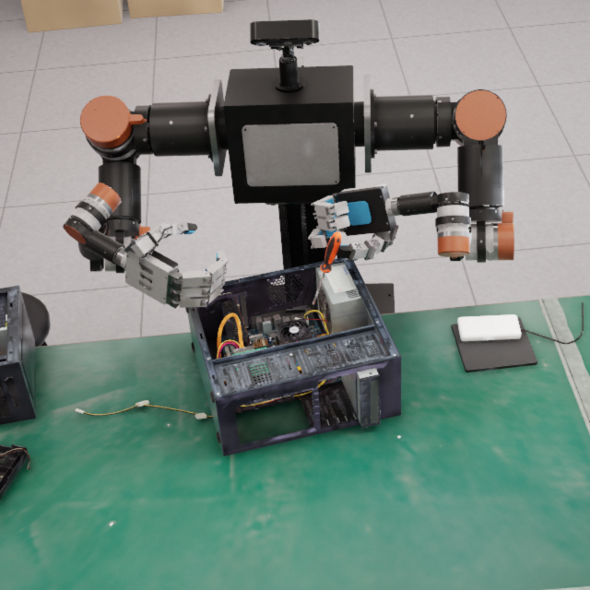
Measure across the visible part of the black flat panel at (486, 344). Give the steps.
Actual size ≈ 17.1 cm
Edges: (458, 348), (528, 340)
Apparent size = √((528 − 458)² + (348 − 340)²) = 70 px
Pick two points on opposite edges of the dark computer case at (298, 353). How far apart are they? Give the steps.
Actual size ≈ 42.3 cm
Edges: (200, 374), (390, 334)
Apparent size = √((390 − 200)² + (374 − 334)²) = 194 px
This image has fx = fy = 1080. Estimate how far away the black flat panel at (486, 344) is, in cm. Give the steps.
Distance from the camera = focal length × actual size ÷ apparent size = 1080 × 17.1 ÷ 70 = 263.8 cm
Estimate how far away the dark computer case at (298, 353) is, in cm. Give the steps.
Distance from the camera = focal length × actual size ÷ apparent size = 1080 × 42.3 ÷ 194 = 235.5 cm
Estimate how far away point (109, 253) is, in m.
2.400
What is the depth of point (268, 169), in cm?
264.6
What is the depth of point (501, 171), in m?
2.533
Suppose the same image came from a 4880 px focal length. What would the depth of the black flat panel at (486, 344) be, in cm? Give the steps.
Distance from the camera = focal length × actual size ÷ apparent size = 4880 × 17.1 ÷ 70 = 1192.1 cm
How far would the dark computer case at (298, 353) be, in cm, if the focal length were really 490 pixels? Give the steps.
Distance from the camera = focal length × actual size ÷ apparent size = 490 × 42.3 ÷ 194 = 106.8 cm
